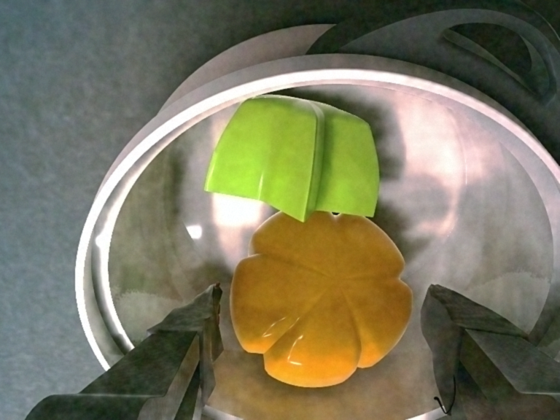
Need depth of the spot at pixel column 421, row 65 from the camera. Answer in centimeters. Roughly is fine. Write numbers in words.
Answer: Twelve centimetres
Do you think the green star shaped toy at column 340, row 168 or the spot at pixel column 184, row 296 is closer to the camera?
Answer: The green star shaped toy at column 340, row 168
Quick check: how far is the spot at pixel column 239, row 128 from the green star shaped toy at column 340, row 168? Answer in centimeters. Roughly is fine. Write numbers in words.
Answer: Three centimetres
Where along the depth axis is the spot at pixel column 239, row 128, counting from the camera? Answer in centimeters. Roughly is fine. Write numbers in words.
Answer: Fifteen centimetres
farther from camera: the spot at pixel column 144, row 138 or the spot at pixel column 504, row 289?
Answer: The spot at pixel column 504, row 289
